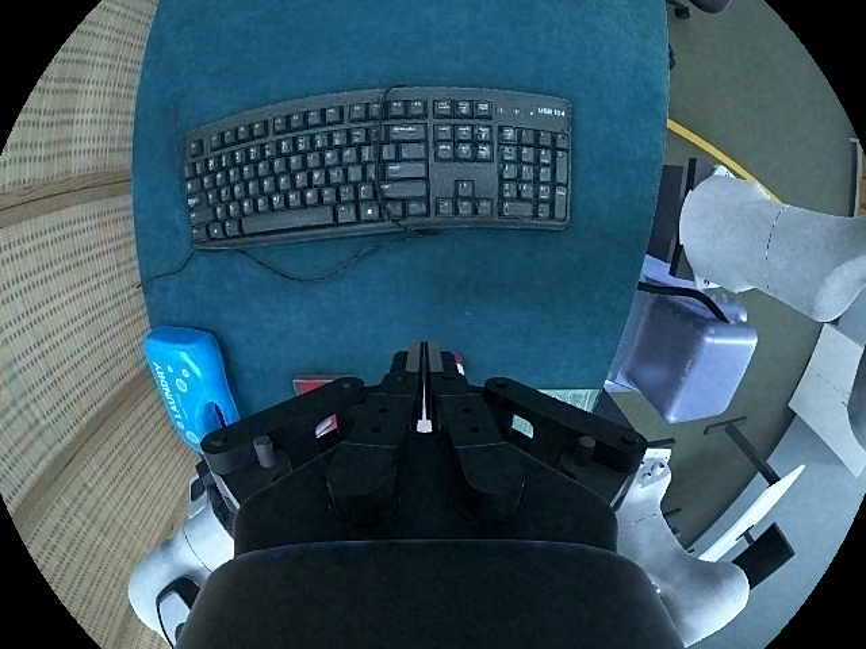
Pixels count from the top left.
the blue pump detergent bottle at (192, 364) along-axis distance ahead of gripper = 7 in
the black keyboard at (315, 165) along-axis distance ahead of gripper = 7 in
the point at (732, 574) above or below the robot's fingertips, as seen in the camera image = below
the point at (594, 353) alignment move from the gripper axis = right: 9 in; down: 4 in
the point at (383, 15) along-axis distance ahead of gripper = 7 in
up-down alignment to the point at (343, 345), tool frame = down: 3 in
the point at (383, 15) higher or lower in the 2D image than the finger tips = higher
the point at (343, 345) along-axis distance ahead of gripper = 9 in
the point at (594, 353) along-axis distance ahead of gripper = 9 in
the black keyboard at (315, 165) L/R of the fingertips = left
